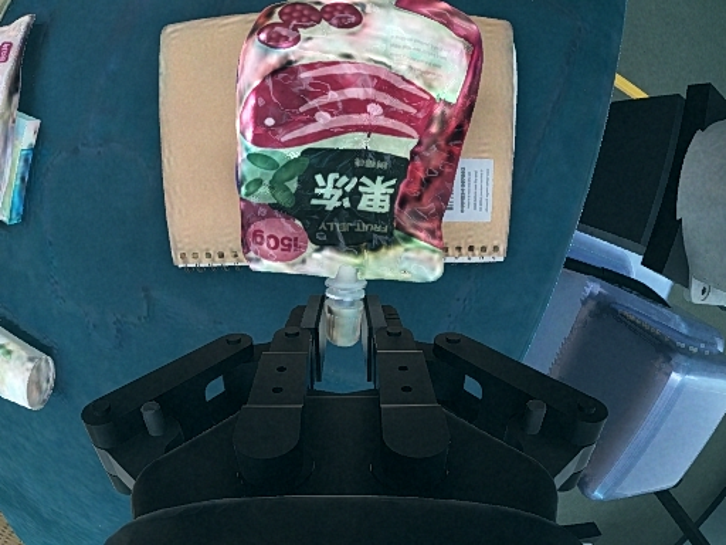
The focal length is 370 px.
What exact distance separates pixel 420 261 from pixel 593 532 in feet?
1.62

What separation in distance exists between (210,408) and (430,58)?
0.456 feet

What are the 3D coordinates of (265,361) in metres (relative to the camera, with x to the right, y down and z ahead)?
(-0.024, 0.022, 0.088)

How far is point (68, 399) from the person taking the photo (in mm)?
262

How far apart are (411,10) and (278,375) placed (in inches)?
5.06

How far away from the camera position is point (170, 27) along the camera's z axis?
16.2cm

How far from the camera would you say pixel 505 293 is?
0.801ft

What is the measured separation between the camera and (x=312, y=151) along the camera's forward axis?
0.400 ft

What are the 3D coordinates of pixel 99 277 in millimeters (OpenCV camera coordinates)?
(-199, 4, 228)

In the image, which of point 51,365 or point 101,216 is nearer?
point 101,216

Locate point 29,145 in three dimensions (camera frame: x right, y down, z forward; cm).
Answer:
(-25.7, -9.8, 18.7)

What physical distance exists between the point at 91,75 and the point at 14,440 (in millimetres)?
452

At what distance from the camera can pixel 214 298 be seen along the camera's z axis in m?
0.24

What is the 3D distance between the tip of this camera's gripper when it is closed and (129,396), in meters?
0.10

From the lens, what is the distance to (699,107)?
0.613 feet

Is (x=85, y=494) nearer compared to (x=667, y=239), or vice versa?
(x=667, y=239)

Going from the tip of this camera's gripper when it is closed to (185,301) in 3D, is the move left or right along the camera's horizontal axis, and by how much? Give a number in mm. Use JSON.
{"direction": "left", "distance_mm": 117}

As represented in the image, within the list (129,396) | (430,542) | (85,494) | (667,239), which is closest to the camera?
(430,542)

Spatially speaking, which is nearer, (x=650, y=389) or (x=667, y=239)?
(x=667, y=239)

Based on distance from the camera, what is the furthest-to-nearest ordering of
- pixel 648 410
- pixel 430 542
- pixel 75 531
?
pixel 75 531 > pixel 648 410 > pixel 430 542

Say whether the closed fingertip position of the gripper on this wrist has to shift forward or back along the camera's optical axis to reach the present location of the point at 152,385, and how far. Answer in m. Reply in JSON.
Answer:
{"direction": "back", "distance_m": 0.073}

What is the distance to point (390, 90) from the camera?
0.12 m

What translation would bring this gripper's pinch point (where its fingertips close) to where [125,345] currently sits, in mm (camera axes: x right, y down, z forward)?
(-181, 37, 91)

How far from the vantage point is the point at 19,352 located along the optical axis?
21.1 cm

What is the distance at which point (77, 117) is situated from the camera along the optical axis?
0.630ft

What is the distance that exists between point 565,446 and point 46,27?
0.39 m
